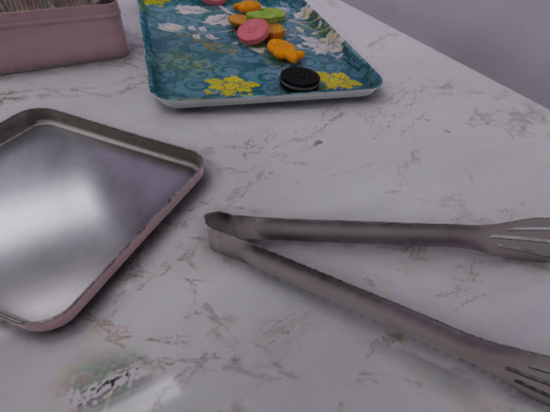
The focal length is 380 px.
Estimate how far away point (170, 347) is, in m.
0.219
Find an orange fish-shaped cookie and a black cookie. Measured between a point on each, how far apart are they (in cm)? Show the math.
Orange fish-shaped cookie: pixel (276, 47), depth ≈ 49.0 cm
Black cookie: pixel (288, 78), depth ≈ 43.1 cm
Offset across the image ≈ 6.9 cm
Depth offset = 49.0 - 43.1 = 5.9 cm
Total distance = √(offset across the image² + depth offset²) = √(6.9² + 5.9²) = 9.1 cm
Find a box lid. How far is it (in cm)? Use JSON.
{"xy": [42, 174], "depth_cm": 30.9}
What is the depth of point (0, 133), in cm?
33.0
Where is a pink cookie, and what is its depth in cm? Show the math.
Position in the image: (250, 29)
Edge pixels: (238, 36), (268, 26)
Size in the image = √((268 - 238)² + (36 - 26)²) = 32 px
Physical size ≈ 4.3 cm
Depth = focal length · physical size / size in the image = 380 · 4.3 / 32 = 51.1 cm
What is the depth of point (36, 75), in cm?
41.9
